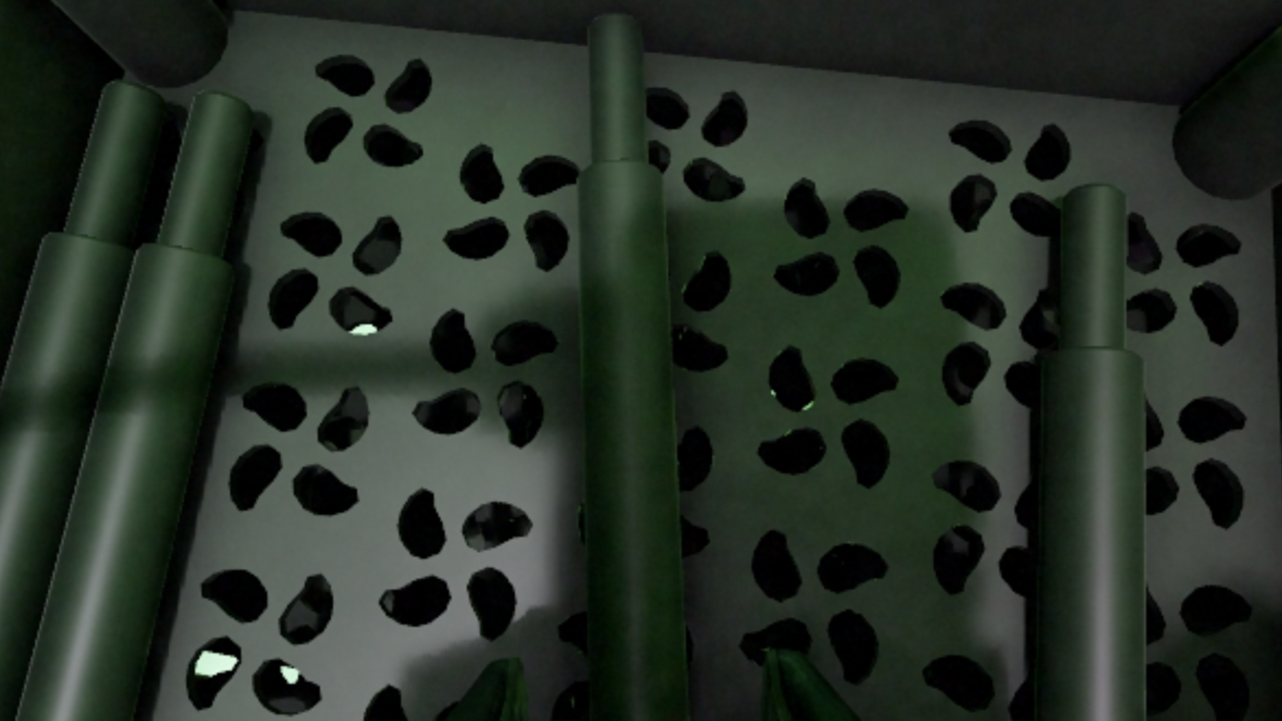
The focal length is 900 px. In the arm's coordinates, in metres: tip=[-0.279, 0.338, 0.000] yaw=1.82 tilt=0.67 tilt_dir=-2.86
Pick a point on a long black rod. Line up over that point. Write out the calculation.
Long black rod: pixel (634, 658)
Going straight down, the gripper lands at: (640, 701)
Offset right in the picture ≈ 0.000 m
Offset up in the picture ≈ 0.004 m
Picture right, in the arm's axes = (cos(yaw), sin(yaw)) = (cos(1.82), sin(1.82)) = (-0.247, 0.969)
Picture up, in the arm's axes = (-sin(yaw), cos(yaw)) = (-0.969, -0.247)
Move = offset right * picture right + offset up * picture up = 0.000 * (-0.247, 0.969) + 0.004 * (-0.969, -0.247) = (-0.004, -0.001) m
New position = tip + move = (-0.279, 0.338) + (-0.004, -0.001) = (-0.283, 0.337) m
Length of the move = sqrt((-0.004)^2 + (-0.001)^2) = 0.004 m
Lined up to begin with (within 0.02 m)? 0.004 < 0.02, so yes
